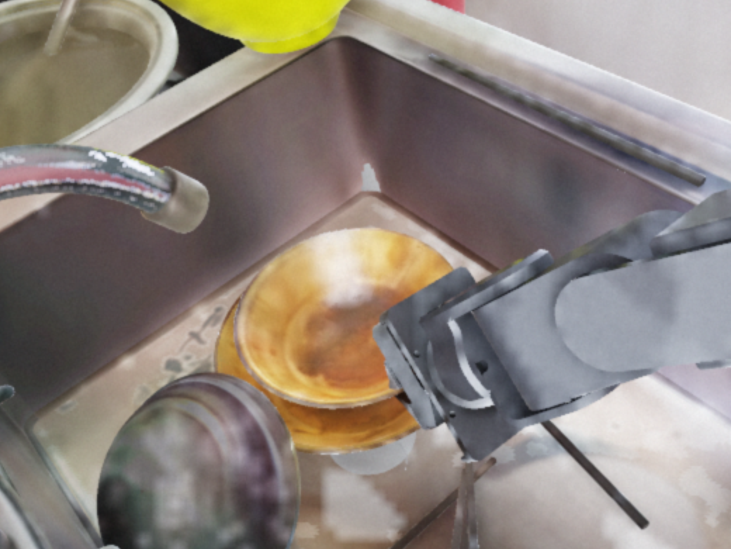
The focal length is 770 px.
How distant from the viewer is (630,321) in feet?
1.023

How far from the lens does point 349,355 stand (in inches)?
23.82

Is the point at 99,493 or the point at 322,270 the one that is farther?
the point at 322,270

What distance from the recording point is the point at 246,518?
1.590 feet

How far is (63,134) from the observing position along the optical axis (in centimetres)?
76.4

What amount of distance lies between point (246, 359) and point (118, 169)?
0.309 metres

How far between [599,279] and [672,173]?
21.4 cm

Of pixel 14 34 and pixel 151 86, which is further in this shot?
pixel 14 34

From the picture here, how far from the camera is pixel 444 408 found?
445 mm

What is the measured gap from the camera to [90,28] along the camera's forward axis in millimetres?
909

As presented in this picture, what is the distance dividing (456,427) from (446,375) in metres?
0.043

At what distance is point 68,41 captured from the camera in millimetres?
896

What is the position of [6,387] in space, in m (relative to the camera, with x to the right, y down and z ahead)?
(-0.185, 0.058, 0.395)

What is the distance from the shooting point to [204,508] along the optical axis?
48.0 cm

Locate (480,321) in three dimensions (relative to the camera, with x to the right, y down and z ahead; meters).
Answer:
(0.057, 0.023, 0.384)

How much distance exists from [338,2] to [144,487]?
39.5 centimetres

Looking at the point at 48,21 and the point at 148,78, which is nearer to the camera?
the point at 148,78
